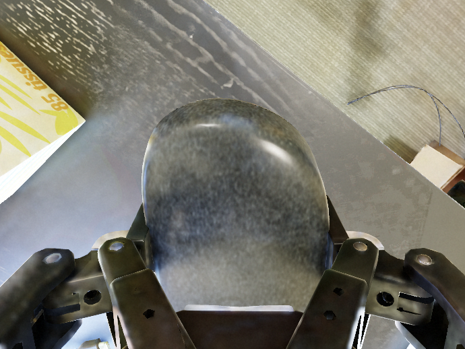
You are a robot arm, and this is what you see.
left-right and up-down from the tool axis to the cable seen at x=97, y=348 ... 5.8 inches left, 9.8 inches down.
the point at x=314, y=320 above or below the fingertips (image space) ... Below.
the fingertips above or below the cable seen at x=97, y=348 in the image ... Above.
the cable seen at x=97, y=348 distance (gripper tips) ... 12.7 inches.
